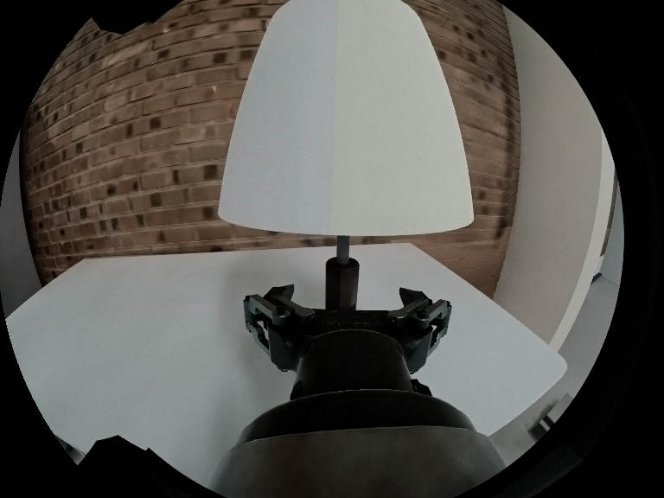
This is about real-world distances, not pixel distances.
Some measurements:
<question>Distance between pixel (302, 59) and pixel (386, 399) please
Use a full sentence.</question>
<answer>Pixel (386, 399) lies at a distance from pixel (302, 59) of about 6 inches.</answer>
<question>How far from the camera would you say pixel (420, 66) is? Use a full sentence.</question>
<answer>Measured from the camera, pixel (420, 66) is 4 inches away.</answer>
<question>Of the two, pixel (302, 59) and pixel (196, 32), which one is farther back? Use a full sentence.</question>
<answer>As for pixel (302, 59) and pixel (196, 32), the farther away is pixel (196, 32).</answer>
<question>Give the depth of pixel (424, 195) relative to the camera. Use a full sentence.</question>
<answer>Pixel (424, 195) lies at roughly 4 inches from the camera.</answer>
